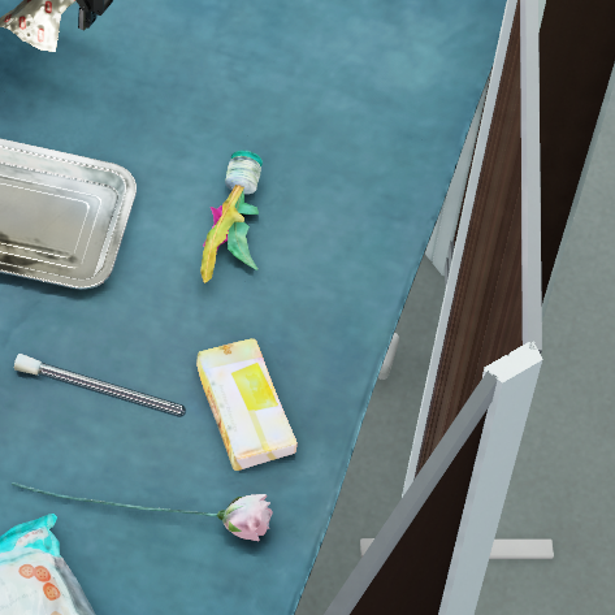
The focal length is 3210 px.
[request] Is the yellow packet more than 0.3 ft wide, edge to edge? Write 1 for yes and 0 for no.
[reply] 0
